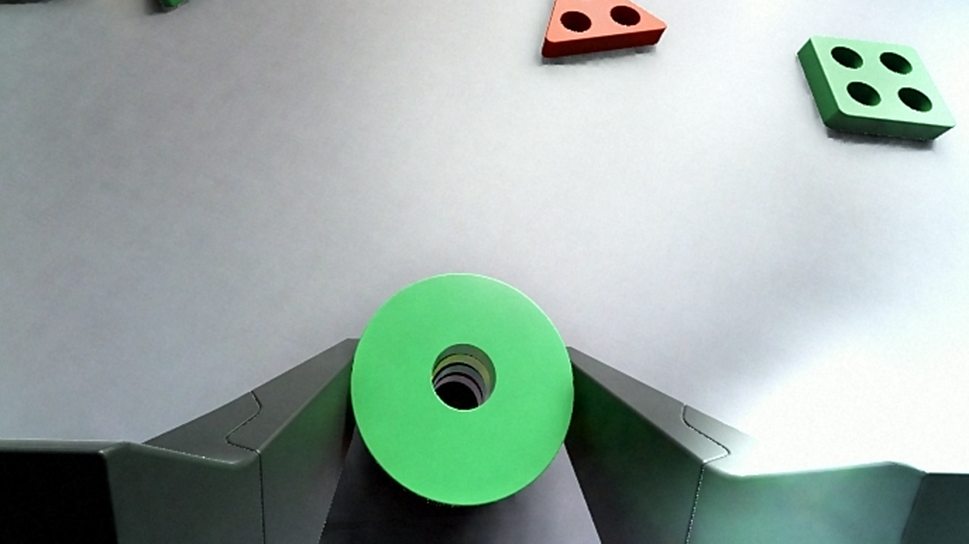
The physical width of the green ring comes out to 4 cm.
Looking at the green square @ [858, 92] and the green ring, what sits nearer the lens is the green ring.
